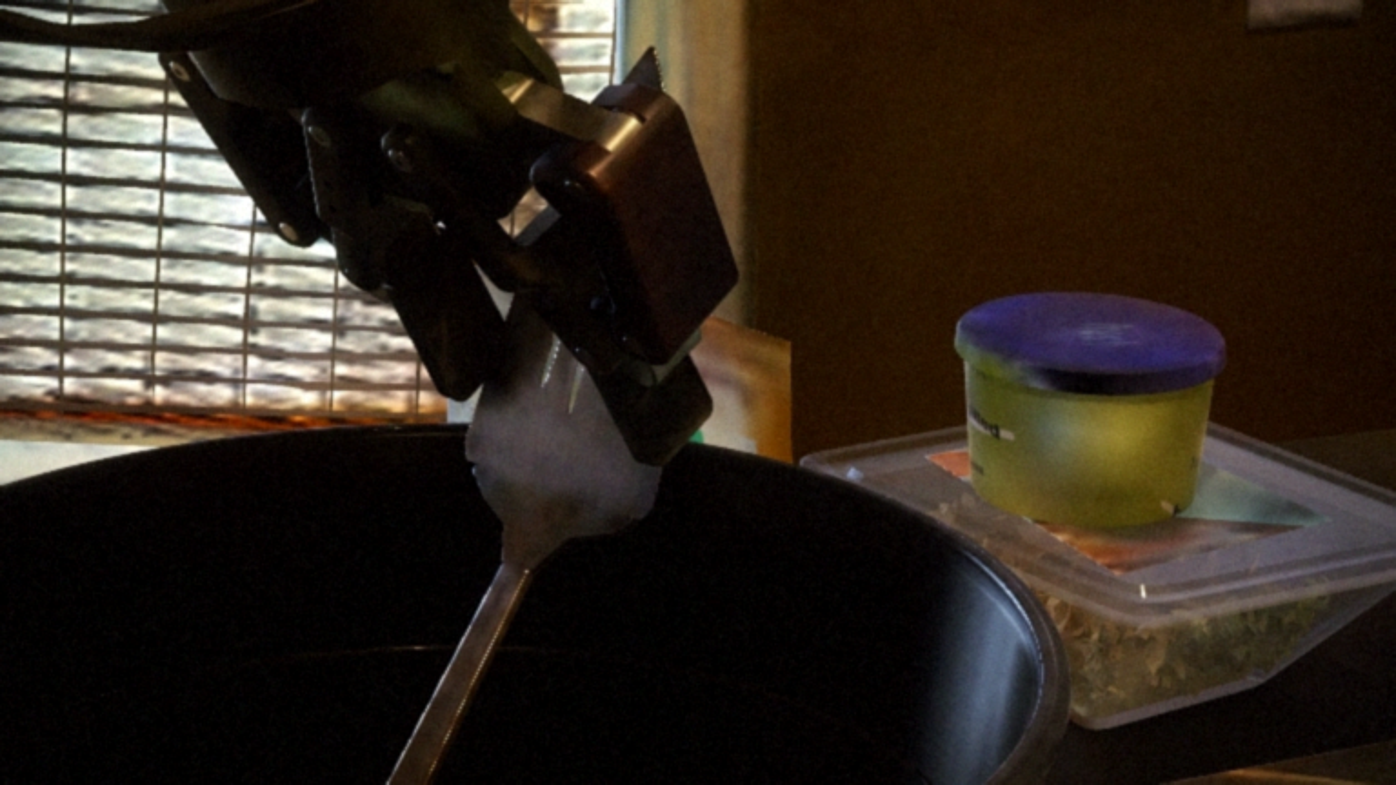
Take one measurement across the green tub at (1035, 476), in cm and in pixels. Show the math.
Real size ≈ 8.5 cm
Edge pixels: (969, 440), (1201, 456)
Size in pixels = √((1201 - 969)² + (456 - 440)²) = 233 px
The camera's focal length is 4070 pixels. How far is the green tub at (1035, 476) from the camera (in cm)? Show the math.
Distance from the camera = focal length × real size / size in pixels = 4070 × 8.5 / 233 = 148.5 cm
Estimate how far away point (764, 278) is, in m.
2.26
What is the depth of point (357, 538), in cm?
98.6
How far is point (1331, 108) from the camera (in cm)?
234.0
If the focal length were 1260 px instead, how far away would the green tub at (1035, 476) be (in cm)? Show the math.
Distance from the camera = focal length × real size / size in pixels = 1260 × 8.5 / 233 = 46.0 cm
